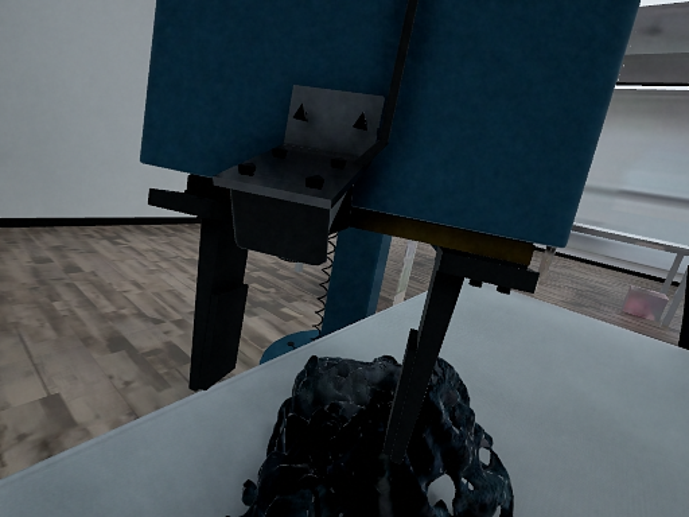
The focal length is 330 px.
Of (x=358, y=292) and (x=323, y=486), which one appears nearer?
(x=323, y=486)

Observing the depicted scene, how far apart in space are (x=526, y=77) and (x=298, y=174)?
0.209 feet

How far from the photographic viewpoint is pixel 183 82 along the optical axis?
10.7 cm

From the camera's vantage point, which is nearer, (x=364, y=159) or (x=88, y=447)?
(x=364, y=159)

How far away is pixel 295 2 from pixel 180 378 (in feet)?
5.19

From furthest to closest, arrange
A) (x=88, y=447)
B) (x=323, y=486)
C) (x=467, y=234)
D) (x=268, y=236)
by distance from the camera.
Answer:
1. (x=88, y=447)
2. (x=323, y=486)
3. (x=467, y=234)
4. (x=268, y=236)

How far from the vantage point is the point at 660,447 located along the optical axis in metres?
0.34

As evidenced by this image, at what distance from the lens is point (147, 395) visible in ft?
4.21

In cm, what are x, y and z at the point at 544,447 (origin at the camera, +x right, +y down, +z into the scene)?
(18.8, 17.8, 31.4)

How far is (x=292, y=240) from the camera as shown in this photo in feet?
0.25

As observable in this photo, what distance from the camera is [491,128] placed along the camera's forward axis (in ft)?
0.29

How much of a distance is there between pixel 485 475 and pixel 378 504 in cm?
7.1

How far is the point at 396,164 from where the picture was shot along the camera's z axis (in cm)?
9.5

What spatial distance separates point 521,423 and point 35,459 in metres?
1.32

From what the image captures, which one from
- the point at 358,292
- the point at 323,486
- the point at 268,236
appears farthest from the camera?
the point at 358,292

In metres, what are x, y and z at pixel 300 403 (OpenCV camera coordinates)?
(-0.030, 0.101, 0.232)

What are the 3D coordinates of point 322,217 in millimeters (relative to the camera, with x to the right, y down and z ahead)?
(-5, -9, 71)

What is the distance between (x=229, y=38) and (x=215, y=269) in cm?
7.7

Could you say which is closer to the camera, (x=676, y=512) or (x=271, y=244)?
(x=271, y=244)

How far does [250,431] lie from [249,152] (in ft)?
0.81

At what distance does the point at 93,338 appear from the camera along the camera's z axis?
1.56 meters

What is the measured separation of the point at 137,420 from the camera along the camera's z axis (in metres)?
0.26

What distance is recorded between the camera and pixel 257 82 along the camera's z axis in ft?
0.33
